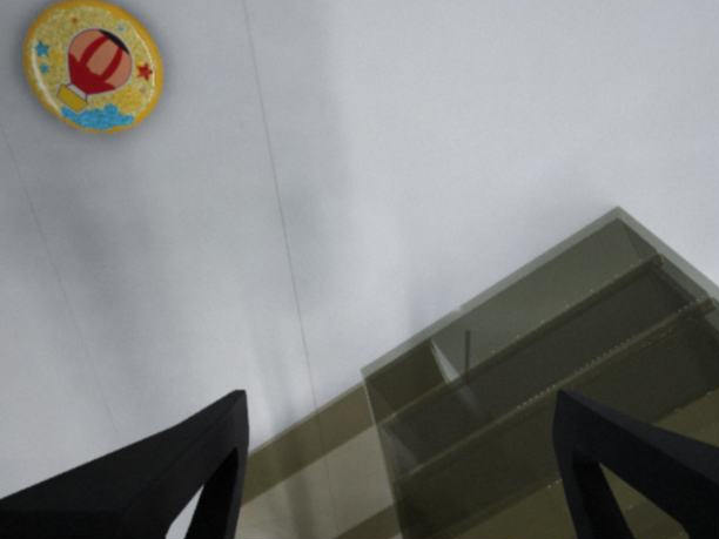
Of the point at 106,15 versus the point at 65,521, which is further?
the point at 106,15

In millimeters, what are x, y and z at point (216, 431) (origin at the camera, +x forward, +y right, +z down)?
(128, -28, 31)

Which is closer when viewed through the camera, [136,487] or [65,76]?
[136,487]

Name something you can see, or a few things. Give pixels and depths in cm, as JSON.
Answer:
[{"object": "round yellow badge", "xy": [86, 44], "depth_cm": 21.3}]

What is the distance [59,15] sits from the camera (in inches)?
8.23

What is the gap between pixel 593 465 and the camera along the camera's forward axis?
147 millimetres

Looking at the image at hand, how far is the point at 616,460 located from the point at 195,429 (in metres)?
0.079

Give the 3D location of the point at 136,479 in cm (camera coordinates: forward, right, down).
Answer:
(9.5, -3.2, 3.0)

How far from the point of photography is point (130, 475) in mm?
97

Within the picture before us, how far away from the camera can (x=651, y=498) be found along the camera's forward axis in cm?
11.2

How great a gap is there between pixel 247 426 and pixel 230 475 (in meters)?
0.016

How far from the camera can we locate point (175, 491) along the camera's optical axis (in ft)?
0.342

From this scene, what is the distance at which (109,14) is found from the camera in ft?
0.692

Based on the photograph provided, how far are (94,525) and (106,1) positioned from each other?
181 millimetres

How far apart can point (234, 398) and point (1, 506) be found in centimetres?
6.5

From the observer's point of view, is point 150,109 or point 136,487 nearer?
point 136,487

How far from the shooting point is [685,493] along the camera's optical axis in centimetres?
10.1

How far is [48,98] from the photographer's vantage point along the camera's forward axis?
0.724ft
